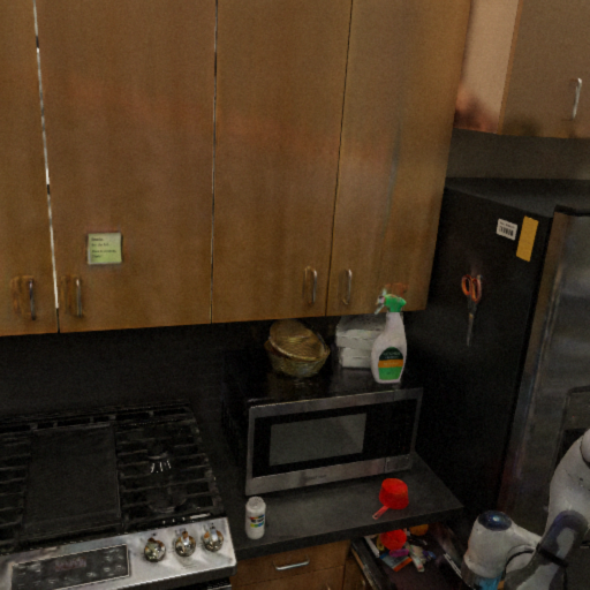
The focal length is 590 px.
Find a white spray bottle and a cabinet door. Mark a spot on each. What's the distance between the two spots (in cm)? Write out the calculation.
White spray bottle: at (394, 335), depth ≈ 172.3 cm
Cabinet door: at (149, 108), depth ≈ 139.3 cm
Gap in the image plane ≈ 85.3 cm
Depth gap = 172.3 - 139.3 = 33.0 cm
Distance = sqrt(gap in the image plane^2 + depth gap^2) = sqrt(85.3^2 + 33.0^2) = 91.5 cm
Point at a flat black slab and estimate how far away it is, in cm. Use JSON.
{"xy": [54, 491], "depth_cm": 153.1}
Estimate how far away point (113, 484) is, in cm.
157.3
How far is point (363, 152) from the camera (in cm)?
160.5
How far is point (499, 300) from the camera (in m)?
1.530
